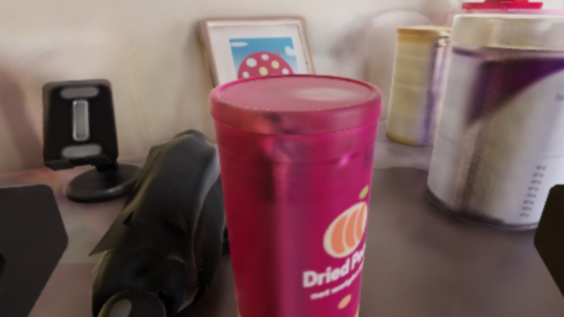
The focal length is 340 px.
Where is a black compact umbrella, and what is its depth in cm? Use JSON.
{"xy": [132, 296], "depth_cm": 18.4}
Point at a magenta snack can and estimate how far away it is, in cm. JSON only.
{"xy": [310, 199], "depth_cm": 14.5}
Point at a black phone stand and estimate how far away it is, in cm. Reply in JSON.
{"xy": [70, 144], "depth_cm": 35.2}
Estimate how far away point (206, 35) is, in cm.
44.1
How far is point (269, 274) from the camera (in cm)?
16.6
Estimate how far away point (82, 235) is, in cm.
32.2
